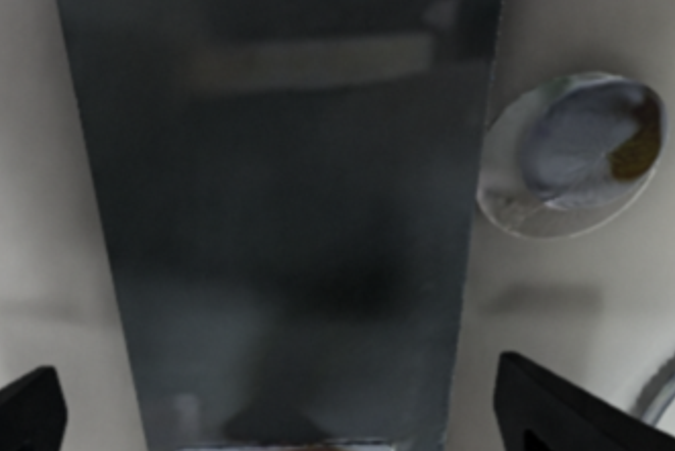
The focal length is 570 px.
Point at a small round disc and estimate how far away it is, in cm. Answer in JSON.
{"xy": [567, 186], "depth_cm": 10.3}
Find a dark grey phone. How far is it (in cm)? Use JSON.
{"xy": [310, 268], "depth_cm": 11.7}
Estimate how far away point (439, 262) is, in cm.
11.5
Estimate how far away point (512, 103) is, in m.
0.107
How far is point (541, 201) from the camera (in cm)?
10.8
